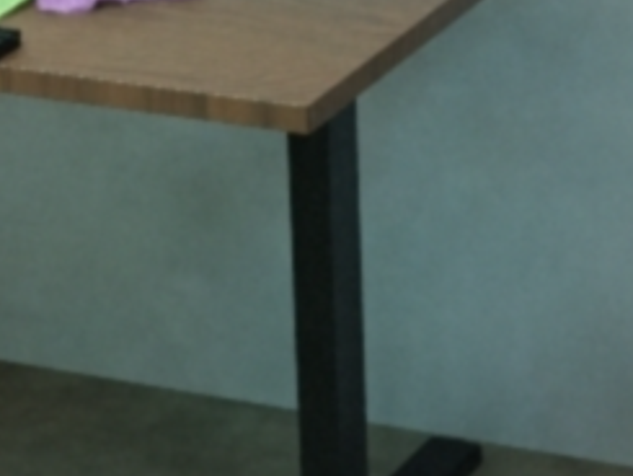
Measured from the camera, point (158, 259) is 5.11m away.
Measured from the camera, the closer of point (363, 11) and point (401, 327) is point (363, 11).
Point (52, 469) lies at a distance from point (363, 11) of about 0.97m.
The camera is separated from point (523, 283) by 4.89m.
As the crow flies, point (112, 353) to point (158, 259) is 0.16m.
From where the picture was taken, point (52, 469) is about 4.96m away.
